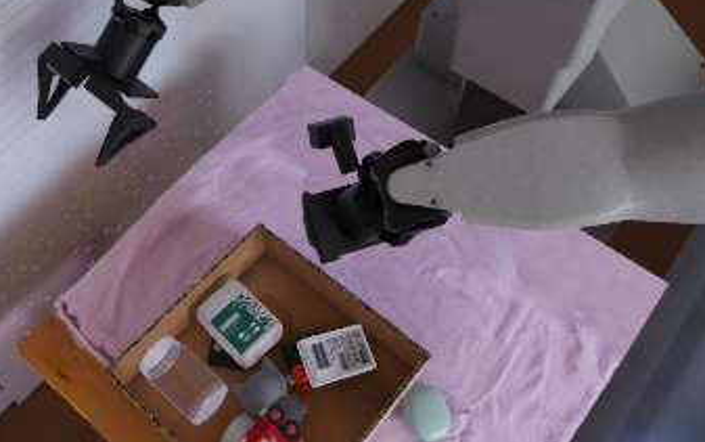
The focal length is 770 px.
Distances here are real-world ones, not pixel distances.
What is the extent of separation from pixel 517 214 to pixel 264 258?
1.412 ft

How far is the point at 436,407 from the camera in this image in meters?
0.872

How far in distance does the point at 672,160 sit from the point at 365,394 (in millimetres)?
447

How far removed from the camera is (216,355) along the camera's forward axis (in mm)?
892

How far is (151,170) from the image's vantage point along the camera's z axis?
4.287 feet

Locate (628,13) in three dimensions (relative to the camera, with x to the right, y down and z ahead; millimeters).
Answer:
(451, -344, 1307)

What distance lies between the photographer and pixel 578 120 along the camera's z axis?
1.958ft

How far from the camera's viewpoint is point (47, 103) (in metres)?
0.836

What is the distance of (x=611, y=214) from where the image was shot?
1.958 ft

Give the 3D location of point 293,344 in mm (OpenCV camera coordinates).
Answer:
(-69, 139, 884)

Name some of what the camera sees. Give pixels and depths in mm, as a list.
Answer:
- white plastic case [346,350]: 883 mm
- white green swab container [237,327]: 866 mm
- clear plastic jar [176,376]: 834 mm
- red toy train car [264,434]: 796 mm

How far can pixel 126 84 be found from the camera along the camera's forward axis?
799 millimetres

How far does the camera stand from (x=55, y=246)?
1190 mm

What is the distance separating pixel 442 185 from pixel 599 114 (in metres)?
0.127
